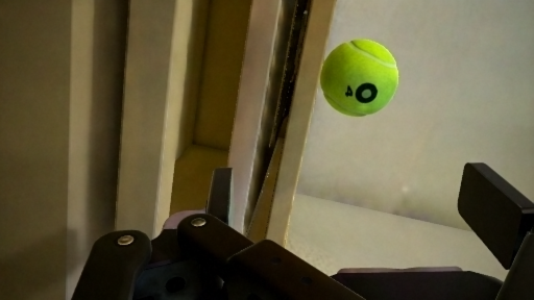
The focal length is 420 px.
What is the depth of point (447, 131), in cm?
88.2
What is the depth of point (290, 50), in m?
0.566
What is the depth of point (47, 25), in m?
0.170
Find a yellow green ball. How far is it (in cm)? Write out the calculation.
Pixel: (369, 81)
Endpoints: (359, 39), (359, 116)
Span in pixels = 116 - 39 = 77 px
True span: about 6.4 cm
Distance = focal length * true span / span in pixels = 420 * 6.4 / 77 = 34.9 cm
